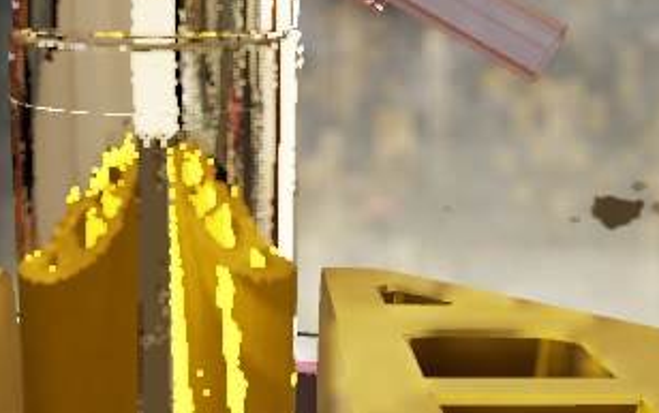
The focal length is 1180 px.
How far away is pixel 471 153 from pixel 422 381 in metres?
0.19

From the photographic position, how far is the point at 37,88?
78mm

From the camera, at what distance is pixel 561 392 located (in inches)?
2.48

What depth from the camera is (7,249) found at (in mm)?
274

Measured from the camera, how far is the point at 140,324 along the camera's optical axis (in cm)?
7.9

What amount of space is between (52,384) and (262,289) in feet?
0.05

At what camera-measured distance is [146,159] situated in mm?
76

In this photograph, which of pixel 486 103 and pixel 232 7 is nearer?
pixel 232 7

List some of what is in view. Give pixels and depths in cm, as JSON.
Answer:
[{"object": "shiny metallic cylinder", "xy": [116, 386], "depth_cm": 8.0}]

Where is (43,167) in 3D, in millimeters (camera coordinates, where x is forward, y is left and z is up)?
(79, 19, 3)

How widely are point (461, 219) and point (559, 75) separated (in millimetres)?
35

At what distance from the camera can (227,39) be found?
7.8 centimetres

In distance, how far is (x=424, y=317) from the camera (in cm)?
7.8

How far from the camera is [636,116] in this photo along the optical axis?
242 millimetres

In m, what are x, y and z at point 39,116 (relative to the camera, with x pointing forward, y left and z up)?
(0.078, 0.019, 0.006)

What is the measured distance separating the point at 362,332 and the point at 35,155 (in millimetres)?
25

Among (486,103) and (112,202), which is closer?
(112,202)
